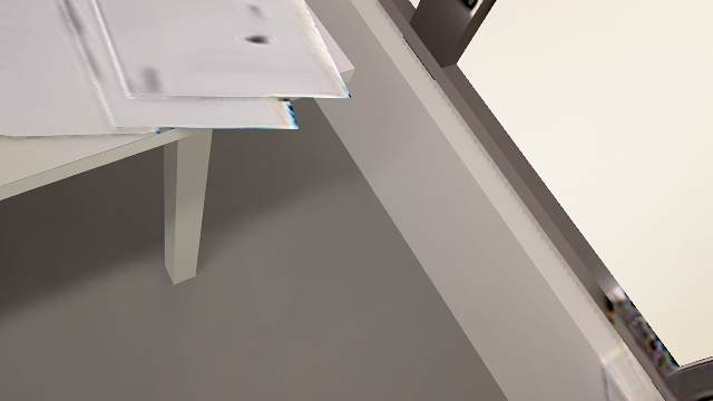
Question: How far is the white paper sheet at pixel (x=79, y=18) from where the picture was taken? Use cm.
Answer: 67.0

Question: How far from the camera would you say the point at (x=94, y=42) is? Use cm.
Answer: 66.1

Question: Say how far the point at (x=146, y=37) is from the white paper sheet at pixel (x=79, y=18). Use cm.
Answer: 7.4

